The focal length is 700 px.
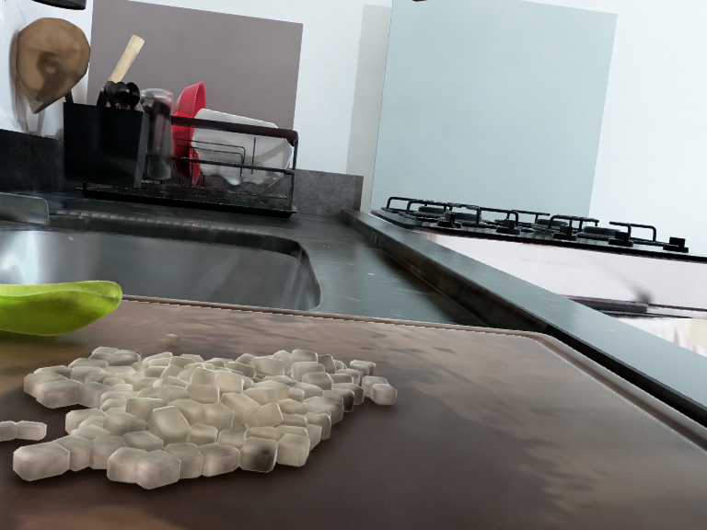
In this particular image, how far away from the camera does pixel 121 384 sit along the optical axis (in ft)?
0.522

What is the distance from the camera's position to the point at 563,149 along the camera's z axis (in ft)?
5.240

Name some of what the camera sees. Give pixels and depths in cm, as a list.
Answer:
- green pepper (35, 302): 19.6 cm
- black dish rack (105, 155): 116.8 cm
- drinking glass (162, 169): 127.5 cm

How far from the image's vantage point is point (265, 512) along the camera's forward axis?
0.377ft

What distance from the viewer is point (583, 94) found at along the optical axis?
1.586 meters

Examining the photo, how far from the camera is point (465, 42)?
1.548m

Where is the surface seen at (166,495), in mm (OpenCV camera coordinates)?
(-31, 38, 117)

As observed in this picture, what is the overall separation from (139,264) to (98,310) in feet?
2.364

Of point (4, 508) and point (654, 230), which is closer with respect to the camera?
point (4, 508)

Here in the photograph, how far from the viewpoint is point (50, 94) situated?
1.145 m

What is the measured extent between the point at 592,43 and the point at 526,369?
1517 mm

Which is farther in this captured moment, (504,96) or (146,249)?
(504,96)

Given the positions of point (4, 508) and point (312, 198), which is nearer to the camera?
point (4, 508)

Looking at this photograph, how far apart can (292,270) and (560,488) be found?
71.5 cm

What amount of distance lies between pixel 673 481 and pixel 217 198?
4.839ft

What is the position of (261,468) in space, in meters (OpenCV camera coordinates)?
(-0.017, 0.038, 0.129)

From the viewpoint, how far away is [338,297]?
455 mm

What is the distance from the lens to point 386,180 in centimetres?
156.9
